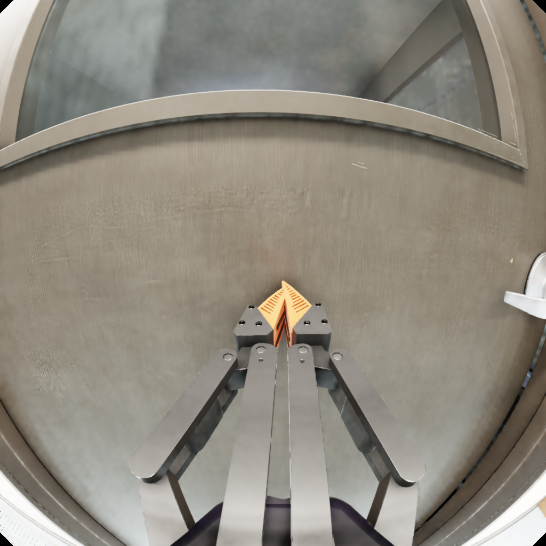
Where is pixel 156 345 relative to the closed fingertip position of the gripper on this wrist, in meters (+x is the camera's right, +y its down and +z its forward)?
(-0.110, 0.043, 0.009)

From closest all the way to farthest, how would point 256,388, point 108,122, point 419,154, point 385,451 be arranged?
point 385,451 → point 256,388 → point 108,122 → point 419,154

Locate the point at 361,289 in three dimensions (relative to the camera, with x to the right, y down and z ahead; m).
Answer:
(0.073, 0.014, 0.206)

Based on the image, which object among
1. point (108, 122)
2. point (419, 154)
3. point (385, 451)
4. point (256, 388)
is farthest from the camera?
point (419, 154)

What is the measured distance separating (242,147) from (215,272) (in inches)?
3.75

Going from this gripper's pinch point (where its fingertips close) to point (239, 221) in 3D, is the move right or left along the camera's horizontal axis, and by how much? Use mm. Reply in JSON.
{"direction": "left", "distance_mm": 32}

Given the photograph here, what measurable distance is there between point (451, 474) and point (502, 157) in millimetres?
571

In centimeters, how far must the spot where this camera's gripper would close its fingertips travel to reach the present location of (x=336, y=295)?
4.4

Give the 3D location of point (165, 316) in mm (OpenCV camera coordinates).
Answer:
(-90, 36, 201)

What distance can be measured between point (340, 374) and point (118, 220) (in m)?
0.191

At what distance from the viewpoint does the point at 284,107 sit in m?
0.160

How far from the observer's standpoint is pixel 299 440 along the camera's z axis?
8.2 cm

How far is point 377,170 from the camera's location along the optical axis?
0.182 m

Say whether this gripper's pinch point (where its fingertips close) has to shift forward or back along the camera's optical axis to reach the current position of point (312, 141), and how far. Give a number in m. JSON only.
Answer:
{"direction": "back", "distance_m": 0.024}

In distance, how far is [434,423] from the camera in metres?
0.264

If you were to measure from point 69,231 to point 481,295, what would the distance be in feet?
1.353

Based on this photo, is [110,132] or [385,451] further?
[110,132]

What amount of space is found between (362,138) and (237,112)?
0.318 ft

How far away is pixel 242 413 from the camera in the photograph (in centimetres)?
9.4

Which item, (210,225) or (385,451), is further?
(210,225)

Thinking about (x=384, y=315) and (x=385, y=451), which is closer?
(x=385, y=451)

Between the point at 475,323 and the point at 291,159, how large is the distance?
0.861 ft

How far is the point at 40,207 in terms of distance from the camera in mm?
168

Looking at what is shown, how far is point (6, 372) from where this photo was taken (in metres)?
0.209

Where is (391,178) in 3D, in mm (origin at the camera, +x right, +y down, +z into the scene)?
(95, -76, 184)

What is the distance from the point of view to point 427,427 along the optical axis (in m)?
0.265

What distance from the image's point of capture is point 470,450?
1.007 feet
